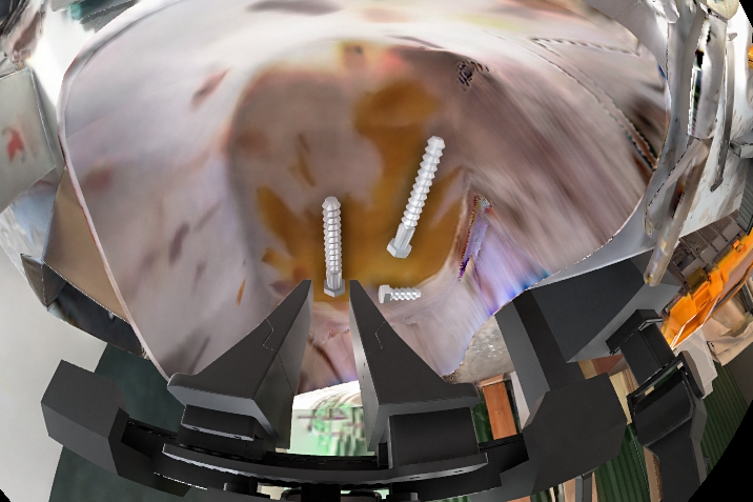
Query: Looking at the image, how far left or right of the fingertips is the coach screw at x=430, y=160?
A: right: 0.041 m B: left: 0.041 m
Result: A: right: 0.041 m
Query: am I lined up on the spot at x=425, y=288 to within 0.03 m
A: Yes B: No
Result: B: No
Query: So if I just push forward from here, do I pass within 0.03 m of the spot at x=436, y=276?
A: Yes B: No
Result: B: No
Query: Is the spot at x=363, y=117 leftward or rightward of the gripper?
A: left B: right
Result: B: right
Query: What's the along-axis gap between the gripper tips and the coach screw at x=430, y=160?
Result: 0.010 m.
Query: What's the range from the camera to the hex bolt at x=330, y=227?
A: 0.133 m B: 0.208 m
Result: A: 0.133 m
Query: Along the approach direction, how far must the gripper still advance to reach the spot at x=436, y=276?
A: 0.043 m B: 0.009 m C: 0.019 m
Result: C: 0.019 m
